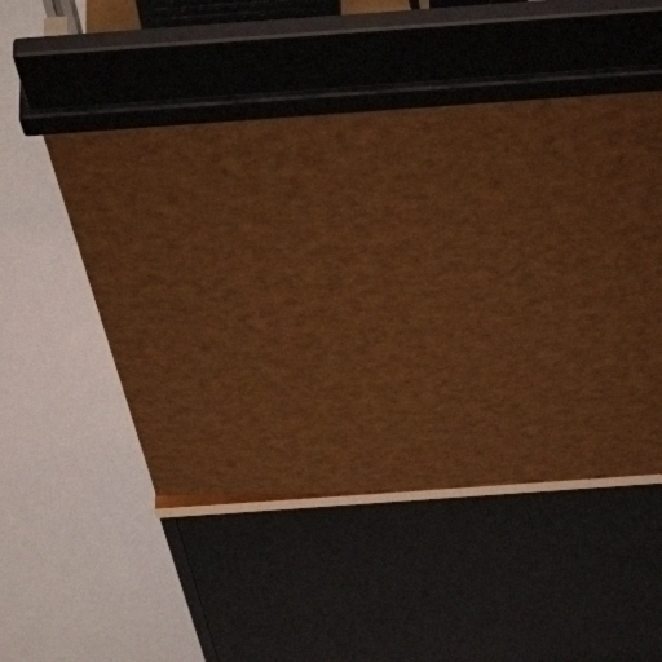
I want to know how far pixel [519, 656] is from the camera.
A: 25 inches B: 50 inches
B
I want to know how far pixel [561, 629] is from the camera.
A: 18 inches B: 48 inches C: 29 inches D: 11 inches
B
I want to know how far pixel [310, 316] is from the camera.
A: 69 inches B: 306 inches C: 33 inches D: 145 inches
C
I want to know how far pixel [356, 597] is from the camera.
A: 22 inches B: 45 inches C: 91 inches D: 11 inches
B
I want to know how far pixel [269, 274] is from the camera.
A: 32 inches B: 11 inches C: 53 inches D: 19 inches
A
